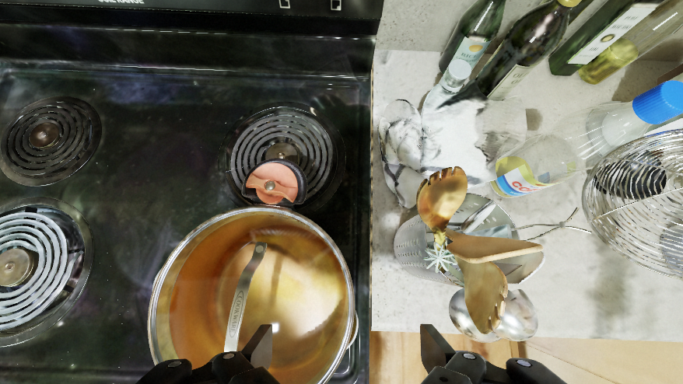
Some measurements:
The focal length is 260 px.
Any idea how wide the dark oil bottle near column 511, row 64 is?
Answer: 0.07 m.
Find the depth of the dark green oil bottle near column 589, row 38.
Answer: 0.50 m.
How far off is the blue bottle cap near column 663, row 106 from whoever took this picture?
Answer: 0.26 m.
